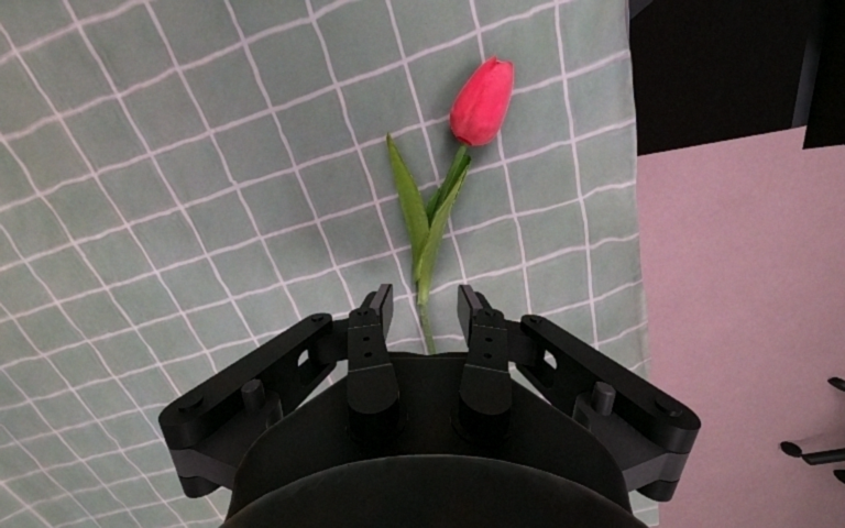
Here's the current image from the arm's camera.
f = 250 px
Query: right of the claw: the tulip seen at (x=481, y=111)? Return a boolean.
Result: True
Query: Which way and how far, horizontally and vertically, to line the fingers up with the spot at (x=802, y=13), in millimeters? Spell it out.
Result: Right two hundred thirty-four millimetres, up one hundred seventy-two millimetres.
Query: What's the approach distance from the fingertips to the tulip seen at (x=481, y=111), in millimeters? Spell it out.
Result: Thirteen millimetres.
